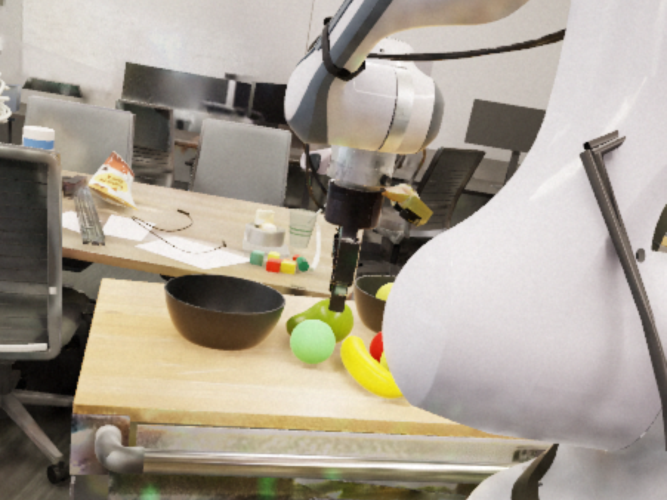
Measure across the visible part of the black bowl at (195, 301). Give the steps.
Real span ≈ 15.2 cm
Endpoints: (168, 312), (282, 312)
Apparent span = 282 - 168 = 114 px
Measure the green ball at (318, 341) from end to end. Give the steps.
Real span ≈ 6.0 cm
Endpoints: (290, 341), (335, 341)
Apparent span = 335 - 290 = 45 px
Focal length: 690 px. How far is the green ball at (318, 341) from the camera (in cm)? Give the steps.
Distance = focal length · real span / apparent span = 690 · 6.0 / 45 = 92.0 cm
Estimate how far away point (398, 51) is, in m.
0.826
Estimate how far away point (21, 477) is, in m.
2.070
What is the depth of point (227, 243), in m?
2.180
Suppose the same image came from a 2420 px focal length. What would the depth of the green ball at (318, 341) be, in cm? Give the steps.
Distance = focal length · real span / apparent span = 2420 · 6.0 / 45 = 322.7 cm
